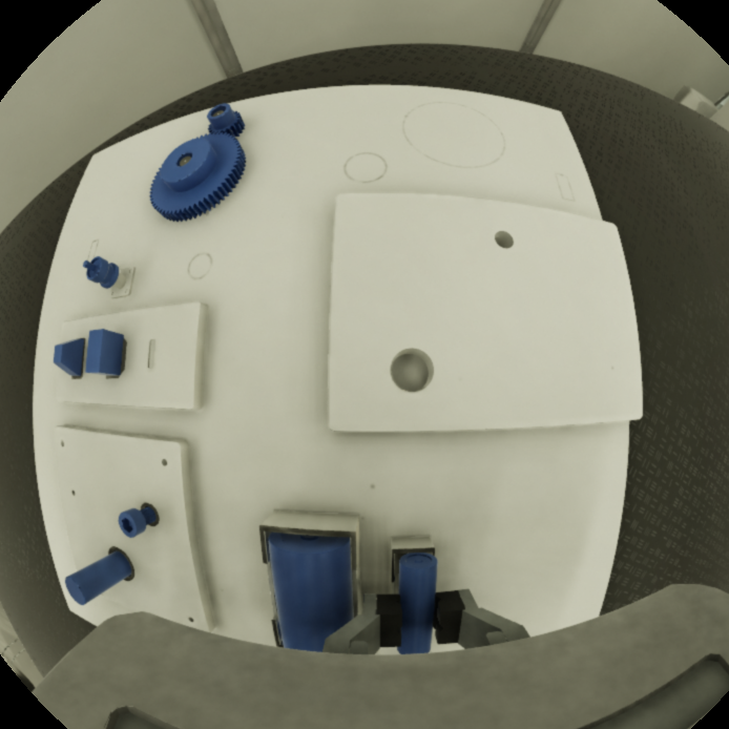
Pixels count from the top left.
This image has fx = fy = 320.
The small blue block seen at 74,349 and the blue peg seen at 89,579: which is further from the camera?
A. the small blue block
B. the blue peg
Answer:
A
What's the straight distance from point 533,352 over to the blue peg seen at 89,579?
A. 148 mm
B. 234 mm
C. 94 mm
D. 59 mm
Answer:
B
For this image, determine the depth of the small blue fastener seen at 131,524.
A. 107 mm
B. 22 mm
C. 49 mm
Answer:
A
